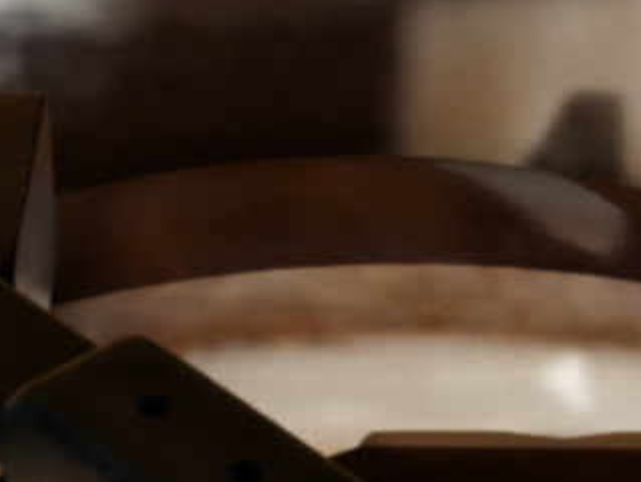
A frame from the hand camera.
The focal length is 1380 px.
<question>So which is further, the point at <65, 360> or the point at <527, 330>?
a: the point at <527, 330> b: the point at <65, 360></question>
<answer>a</answer>
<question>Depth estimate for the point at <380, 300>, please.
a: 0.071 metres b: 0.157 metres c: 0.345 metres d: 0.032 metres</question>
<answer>b</answer>
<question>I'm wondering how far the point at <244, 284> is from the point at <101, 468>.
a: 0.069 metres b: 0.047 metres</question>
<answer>a</answer>
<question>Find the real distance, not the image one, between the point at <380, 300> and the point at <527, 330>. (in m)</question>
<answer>0.017 metres</answer>
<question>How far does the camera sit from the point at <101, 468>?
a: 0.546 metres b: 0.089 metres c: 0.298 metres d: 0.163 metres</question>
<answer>b</answer>
